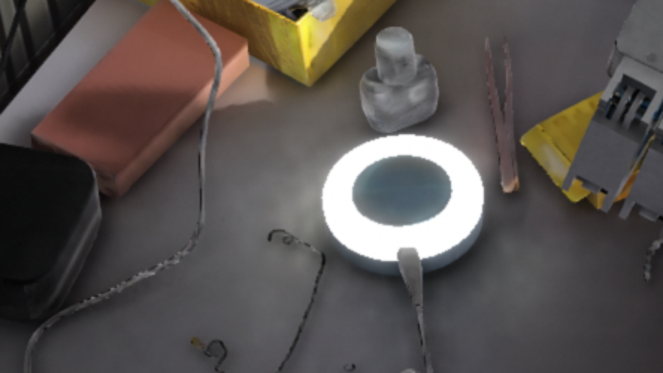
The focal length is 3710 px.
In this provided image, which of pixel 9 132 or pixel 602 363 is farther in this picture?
pixel 9 132

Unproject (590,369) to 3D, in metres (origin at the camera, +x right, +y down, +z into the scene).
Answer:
(0.131, 0.092, 1.874)

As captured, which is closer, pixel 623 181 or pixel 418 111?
pixel 623 181

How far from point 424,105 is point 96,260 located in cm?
19.5

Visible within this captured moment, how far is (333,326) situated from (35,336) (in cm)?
15.5

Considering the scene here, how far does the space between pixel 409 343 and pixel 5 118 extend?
0.282 meters

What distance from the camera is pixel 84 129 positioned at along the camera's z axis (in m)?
1.992

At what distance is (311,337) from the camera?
190.5cm

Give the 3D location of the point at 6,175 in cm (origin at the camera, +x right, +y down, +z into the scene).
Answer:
(-17.0, -0.6, 194.7)

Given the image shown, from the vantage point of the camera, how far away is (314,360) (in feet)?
6.218

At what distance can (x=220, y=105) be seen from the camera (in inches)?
79.57

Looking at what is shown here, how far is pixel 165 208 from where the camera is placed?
6.479ft

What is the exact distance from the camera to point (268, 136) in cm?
200.2

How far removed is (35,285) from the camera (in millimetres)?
1902

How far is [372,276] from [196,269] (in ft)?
0.307

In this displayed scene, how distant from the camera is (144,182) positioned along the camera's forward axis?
198.8cm
